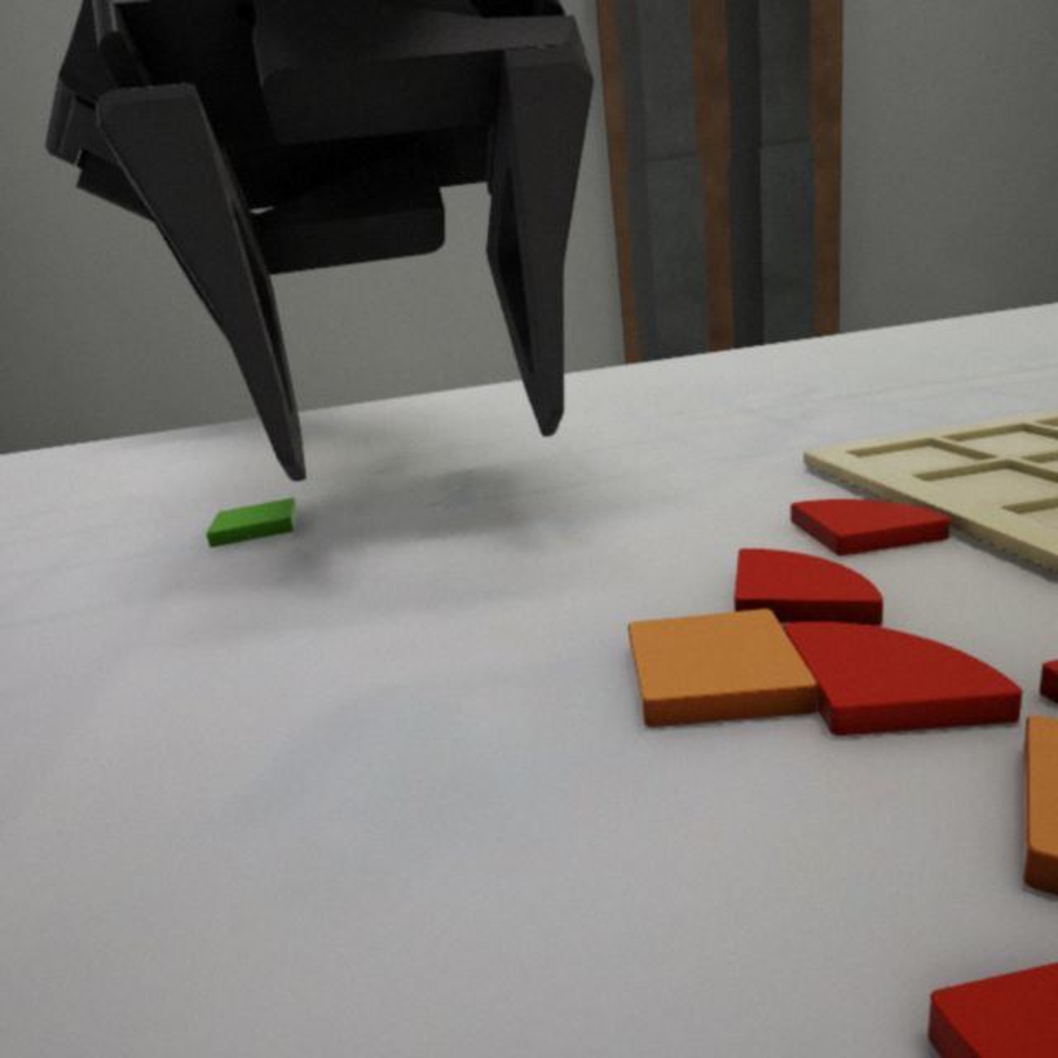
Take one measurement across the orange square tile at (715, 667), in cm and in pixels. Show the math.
Actual size ≈ 2.5 cm
Opposite edges: (634, 675), (803, 659)
Size in the image = sqrt((803 - 634)^2 + (675 - 659)^2) = 170 px
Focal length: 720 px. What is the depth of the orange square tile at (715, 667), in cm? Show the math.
Depth = focal length * actual size / size in the image = 720 * 2.5 / 170 = 10.6 cm
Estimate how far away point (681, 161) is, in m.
0.575
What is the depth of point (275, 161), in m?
0.197
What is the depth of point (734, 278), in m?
0.673
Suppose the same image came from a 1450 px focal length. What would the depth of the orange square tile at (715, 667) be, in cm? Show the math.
Depth = focal length * actual size / size in the image = 1450 * 2.5 / 170 = 21.3 cm
